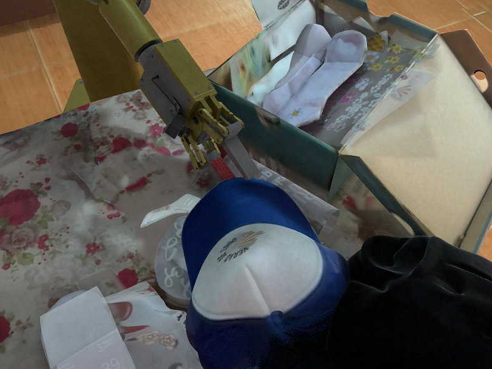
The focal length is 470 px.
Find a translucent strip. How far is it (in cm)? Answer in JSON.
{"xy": [186, 206], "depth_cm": 72.8}
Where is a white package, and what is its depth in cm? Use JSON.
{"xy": [82, 345], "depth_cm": 55.8}
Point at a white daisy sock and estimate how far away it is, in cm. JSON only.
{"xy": [318, 43], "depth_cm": 86.4}
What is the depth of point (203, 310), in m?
0.550
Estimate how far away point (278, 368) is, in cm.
53.2
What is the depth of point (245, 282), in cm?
52.1
